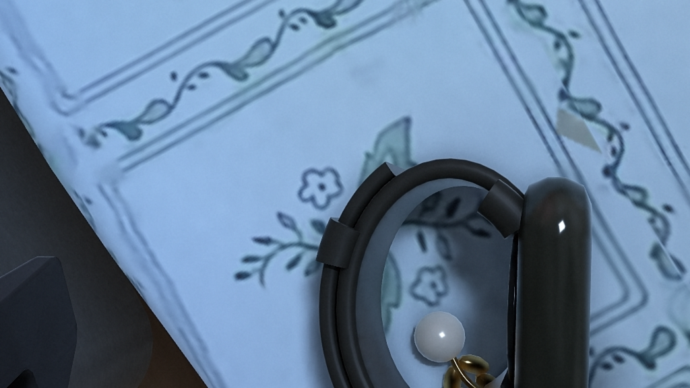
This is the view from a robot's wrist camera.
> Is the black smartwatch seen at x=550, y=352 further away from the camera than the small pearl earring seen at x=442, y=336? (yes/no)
No.
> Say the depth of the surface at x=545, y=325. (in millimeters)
122mm.
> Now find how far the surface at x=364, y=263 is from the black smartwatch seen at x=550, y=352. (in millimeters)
35mm.
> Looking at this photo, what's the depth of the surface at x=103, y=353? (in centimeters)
46.0cm.
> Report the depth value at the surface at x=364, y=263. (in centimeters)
14.0cm.
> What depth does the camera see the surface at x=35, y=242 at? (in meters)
0.445m.
